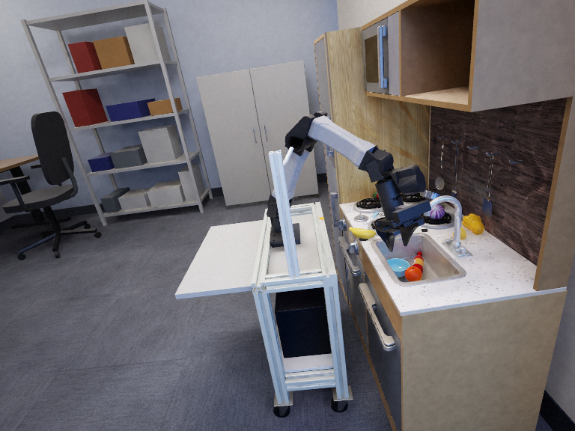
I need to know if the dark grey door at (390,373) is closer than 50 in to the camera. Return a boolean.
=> true
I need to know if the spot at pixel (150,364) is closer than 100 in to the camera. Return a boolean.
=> true
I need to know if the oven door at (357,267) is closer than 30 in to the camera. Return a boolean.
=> false
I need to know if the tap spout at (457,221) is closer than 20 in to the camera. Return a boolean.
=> false
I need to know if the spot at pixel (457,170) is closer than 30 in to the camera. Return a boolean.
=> false
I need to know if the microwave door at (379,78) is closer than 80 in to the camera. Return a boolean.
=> true
